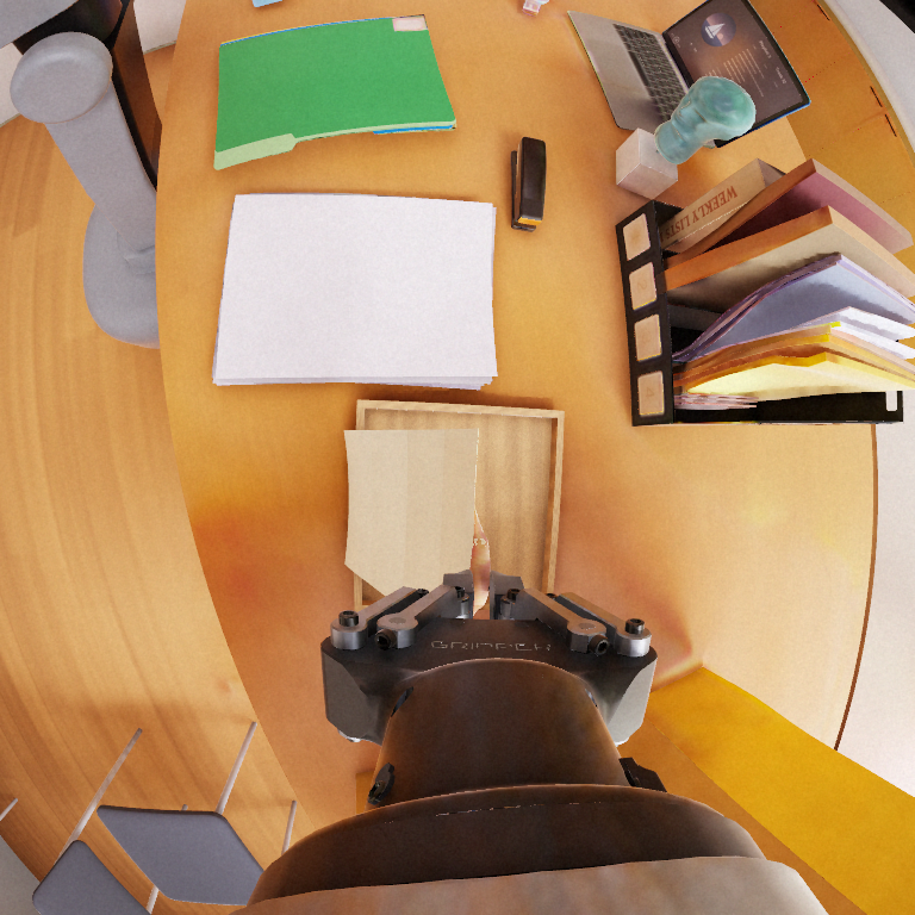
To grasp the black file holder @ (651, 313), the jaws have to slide right.
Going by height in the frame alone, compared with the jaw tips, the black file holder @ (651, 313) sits higher.
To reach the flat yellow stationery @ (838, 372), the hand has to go right.
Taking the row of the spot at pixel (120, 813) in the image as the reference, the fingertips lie above it.
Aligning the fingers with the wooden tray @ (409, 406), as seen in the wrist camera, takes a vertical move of 10.2 centimeters up.
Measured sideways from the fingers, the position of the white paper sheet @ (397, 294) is 8.2 centimeters to the left.
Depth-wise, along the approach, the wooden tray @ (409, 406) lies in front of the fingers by 24.1 centimeters.
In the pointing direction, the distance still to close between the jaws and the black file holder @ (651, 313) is 26.6 centimeters.
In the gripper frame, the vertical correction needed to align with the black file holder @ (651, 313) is 21.9 centimeters up.
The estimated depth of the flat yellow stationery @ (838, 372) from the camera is 29.2 centimeters.
